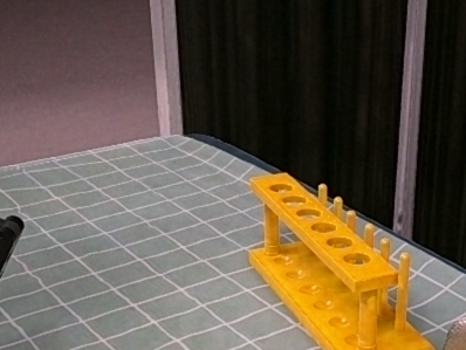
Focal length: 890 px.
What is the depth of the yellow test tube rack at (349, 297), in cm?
78.3
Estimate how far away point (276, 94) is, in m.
1.385
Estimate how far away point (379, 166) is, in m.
1.534
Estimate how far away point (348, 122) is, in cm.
146.9
